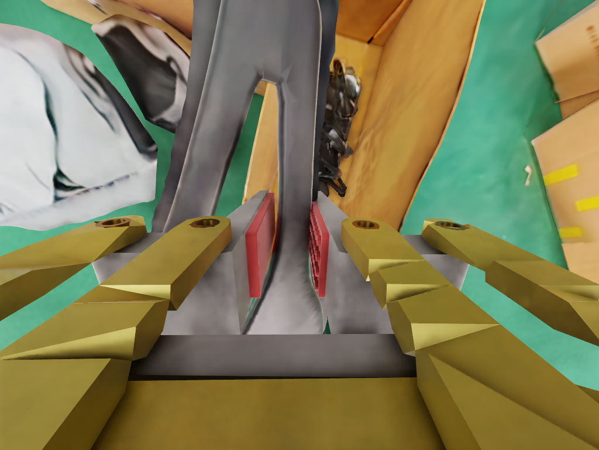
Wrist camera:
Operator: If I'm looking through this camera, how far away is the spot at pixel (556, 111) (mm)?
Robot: 888 millimeters.
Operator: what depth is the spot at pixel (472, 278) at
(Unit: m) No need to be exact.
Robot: 1.04 meters.
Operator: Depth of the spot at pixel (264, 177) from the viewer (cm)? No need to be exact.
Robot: 57 centimeters.
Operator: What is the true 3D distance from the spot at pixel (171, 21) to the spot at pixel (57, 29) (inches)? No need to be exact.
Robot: 26 inches.
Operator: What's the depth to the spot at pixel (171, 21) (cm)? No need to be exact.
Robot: 56 centimeters.
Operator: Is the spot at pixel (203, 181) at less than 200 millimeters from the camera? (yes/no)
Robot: Yes.
